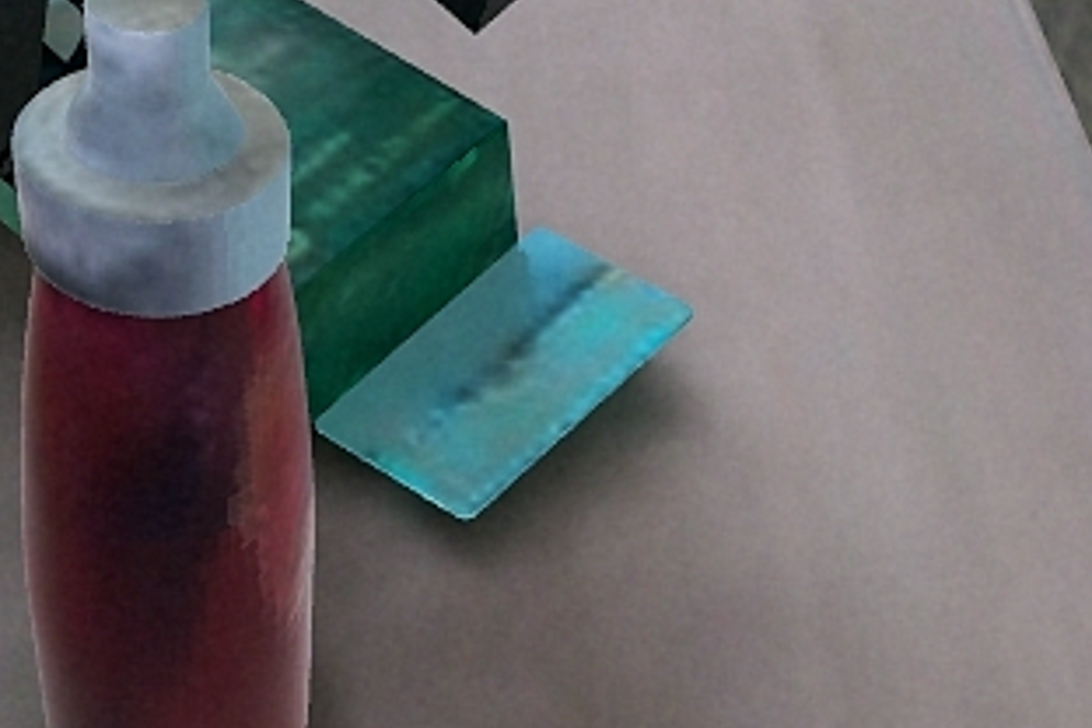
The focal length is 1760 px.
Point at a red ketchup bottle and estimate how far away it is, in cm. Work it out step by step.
Location: (138, 694)
Edge pixels: (24, 562), (314, 549)
Size in pixels = sqrt((314 - 24)^2 + (562 - 549)^2) = 290 px
True size: about 4.9 cm
Depth = focal length * true size / size in pixels = 1760 * 4.9 / 290 = 29.7 cm
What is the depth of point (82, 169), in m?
0.25
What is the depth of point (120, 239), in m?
0.25
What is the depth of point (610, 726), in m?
0.37
